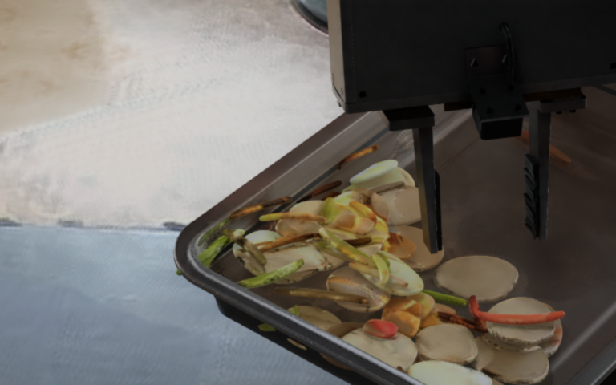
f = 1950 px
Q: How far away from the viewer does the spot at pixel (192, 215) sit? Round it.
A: 9 feet
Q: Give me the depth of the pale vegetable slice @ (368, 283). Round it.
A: 4 feet
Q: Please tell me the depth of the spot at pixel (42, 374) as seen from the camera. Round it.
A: 8 feet
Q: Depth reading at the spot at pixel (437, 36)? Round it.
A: 4 feet
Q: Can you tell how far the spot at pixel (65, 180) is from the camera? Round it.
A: 9 feet
